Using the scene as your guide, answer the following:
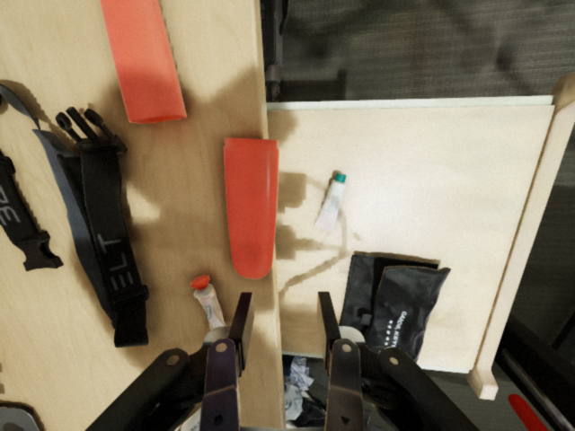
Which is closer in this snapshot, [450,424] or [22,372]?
[450,424]

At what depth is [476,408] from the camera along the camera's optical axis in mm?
1200

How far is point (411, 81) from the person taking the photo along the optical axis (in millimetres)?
801

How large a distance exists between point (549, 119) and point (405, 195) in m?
0.14

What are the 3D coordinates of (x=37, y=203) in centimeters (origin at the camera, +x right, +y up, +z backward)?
(-24.4, 1.2, -21.7)

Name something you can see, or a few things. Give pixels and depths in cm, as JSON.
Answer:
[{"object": "red case", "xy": [252, 196], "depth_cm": 17.4}, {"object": "black strap", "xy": [103, 209], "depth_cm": 18.8}]

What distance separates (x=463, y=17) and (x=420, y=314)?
3.279ft

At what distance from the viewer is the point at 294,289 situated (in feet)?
0.99

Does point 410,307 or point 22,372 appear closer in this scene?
point 410,307

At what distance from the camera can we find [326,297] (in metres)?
0.13

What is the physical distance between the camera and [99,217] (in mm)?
188

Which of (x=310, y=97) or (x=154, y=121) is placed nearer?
(x=154, y=121)

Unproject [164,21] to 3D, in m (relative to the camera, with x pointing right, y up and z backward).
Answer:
(-0.089, 0.141, -0.162)

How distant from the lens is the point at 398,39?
77.0 cm

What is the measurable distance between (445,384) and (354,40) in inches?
65.81

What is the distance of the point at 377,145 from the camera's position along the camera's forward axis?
0.782 ft

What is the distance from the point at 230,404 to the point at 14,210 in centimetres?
28.6

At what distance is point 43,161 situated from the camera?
0.20 m
